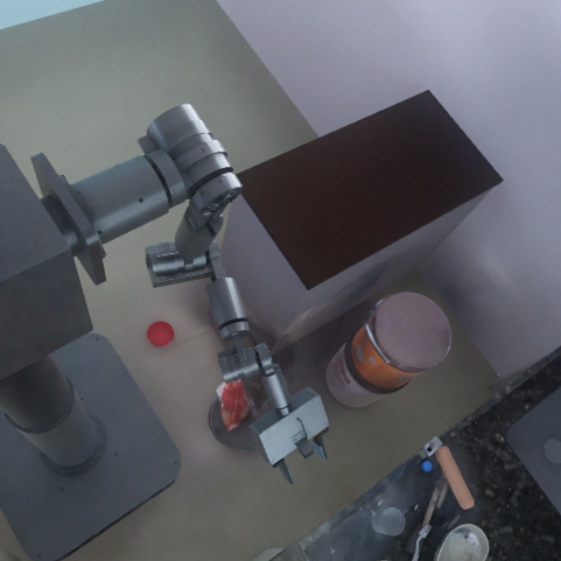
I'd like the distance from the camera to the tall plastic container at [367, 357]. -> 6.9 ft.
How far from the tall plastic container at [367, 357] is the surface at [367, 395]? -> 1.0 ft.
Kindly provide the distance between the surface at [346, 254] and the surface at [289, 420]. -> 2.9 ft.
Which is the closer of the two, the surface at [404, 335] or the surface at [367, 395]? -> The surface at [404, 335].
From where this photo was taken, how far away is the surface at [105, 379]? -> 6.6 ft.
Does the surface at [444, 342] sit beyond the 4.1 ft mark from the camera? -> Yes.
What depth would a depth sensor at the camera report for the surface at [289, 420]? -> 3.8 ft.
